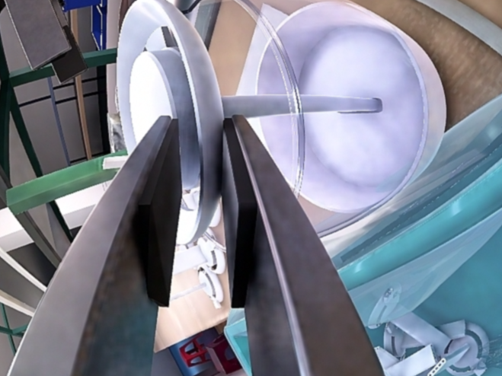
Give me the side offset to the flat strip, measured from the fingertips. Report lengths in m.
=> Right: 0.168 m.
How much approach distance remains between the fingertips and the flat strip, in m?
=> 0.078 m.
